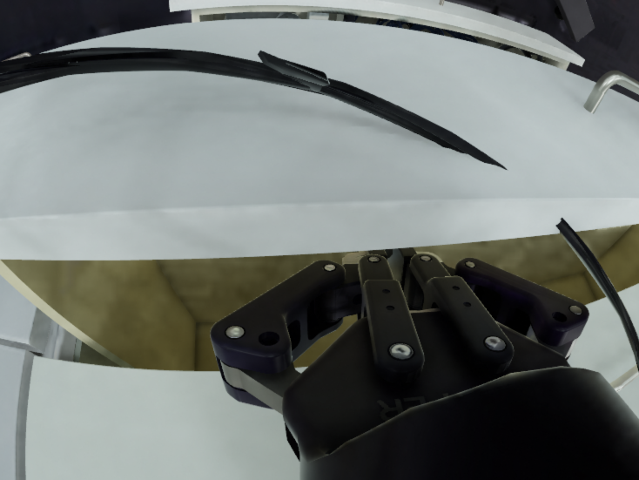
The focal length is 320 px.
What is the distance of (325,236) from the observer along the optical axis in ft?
0.24

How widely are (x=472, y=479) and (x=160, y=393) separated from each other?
155 mm

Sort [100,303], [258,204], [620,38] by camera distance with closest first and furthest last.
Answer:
[258,204], [100,303], [620,38]

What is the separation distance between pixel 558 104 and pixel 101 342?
290 millimetres

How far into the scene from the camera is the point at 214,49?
0.11m

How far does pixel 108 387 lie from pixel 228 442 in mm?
70

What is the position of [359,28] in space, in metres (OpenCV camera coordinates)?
(0.020, -0.112, 0.144)

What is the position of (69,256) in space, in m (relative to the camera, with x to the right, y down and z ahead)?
(-0.067, 0.006, 0.069)

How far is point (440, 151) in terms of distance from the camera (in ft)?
0.26

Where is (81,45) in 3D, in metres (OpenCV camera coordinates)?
(-0.138, -0.105, 0.125)

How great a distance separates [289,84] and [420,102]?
4.8 centimetres

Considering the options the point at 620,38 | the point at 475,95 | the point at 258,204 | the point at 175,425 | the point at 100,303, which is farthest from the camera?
the point at 620,38

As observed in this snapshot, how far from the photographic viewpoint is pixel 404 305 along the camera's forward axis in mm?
91

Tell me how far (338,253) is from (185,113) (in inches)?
8.92

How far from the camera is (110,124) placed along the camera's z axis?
0.256ft

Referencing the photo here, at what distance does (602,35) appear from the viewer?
22.32 inches

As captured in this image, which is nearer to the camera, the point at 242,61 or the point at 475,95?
the point at 242,61

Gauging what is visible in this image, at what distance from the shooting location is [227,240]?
7.1cm

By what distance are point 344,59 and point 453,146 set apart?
0.06 meters

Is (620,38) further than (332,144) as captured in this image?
Yes

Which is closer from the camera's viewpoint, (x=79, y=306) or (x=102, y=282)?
(x=79, y=306)

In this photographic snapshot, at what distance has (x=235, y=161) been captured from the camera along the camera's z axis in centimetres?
7.1

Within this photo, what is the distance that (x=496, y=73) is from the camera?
129mm
